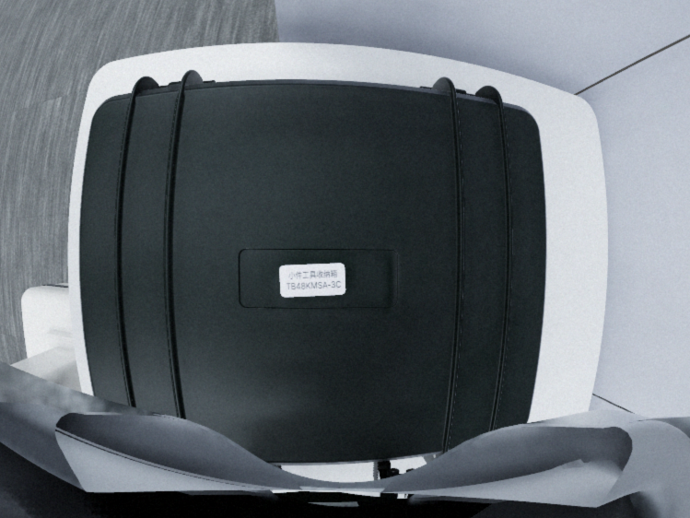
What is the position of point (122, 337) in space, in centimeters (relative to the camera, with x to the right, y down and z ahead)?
(-11.2, 4.0, 13.7)

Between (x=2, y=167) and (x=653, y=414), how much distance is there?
2.043m

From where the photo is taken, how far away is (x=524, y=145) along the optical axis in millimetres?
159

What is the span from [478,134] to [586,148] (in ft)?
0.898

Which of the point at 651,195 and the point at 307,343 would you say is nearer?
the point at 307,343

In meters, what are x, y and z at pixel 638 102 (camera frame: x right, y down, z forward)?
(0.341, -0.181, 0.245)

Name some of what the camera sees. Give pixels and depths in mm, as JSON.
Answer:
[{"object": "black box", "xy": [306, 239], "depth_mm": 148}]

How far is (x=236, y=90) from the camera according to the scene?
5.63 inches

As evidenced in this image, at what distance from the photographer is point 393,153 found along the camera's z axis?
0.152 metres

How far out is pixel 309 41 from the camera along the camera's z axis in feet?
1.067

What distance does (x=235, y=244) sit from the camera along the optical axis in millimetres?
145

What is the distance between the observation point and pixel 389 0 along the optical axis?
0.805 ft

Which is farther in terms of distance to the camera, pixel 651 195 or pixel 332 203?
pixel 651 195

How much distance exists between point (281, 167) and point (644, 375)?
423 mm

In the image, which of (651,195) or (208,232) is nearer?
(208,232)

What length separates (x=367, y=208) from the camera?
0.496 ft

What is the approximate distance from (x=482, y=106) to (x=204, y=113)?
14.4cm

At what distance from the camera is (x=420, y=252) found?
15.4 cm
